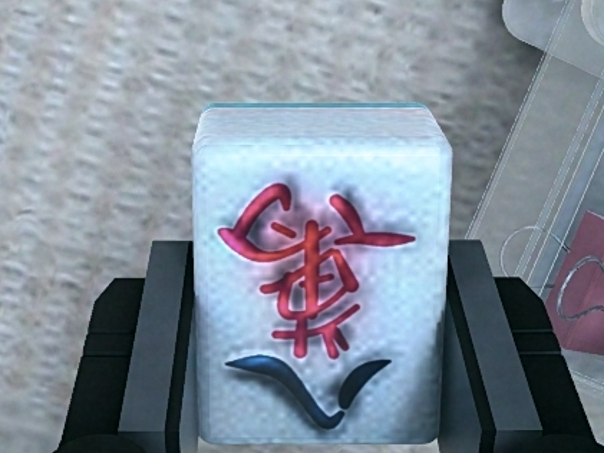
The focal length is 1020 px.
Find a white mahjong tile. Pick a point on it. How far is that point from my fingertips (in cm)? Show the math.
Where the fingertips would meet: pixel (316, 318), depth: about 14.1 cm
White mahjong tile: pixel (330, 227), depth: about 12.6 cm
Ahead = object depth - fingertip depth = 12.6 - 14.1 = -1.5 cm
Right of the fingertips: about 0.1 cm
Down from the fingertips: about -1.4 cm
Total distance = sqrt(ahead^2 + right^2 + down^2) = sqrt((-1.5)^2 + 0.1^2 + (-1.4)^2) = 2.1 cm
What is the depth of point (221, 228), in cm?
12.6
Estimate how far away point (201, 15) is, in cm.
24.5
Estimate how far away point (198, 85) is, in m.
0.247
